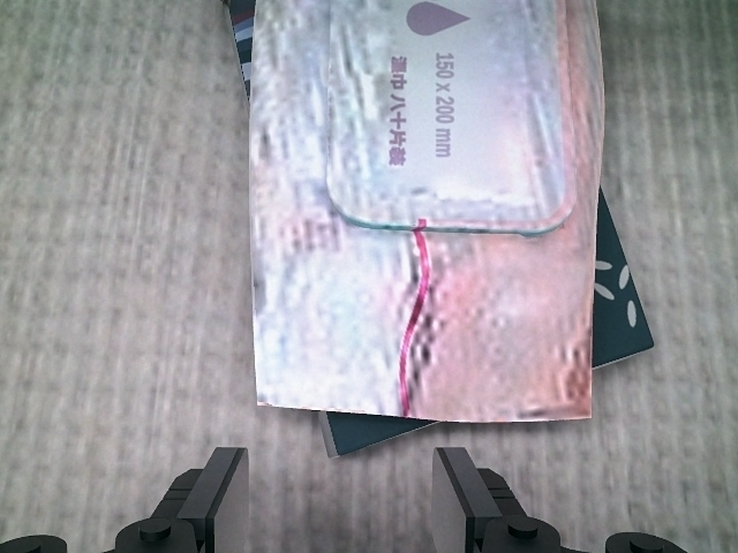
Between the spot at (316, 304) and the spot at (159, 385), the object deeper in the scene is the spot at (159, 385).
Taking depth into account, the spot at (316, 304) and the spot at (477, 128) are 64mm apart.
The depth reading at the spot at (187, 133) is 220mm.
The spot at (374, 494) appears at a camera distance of 189mm.
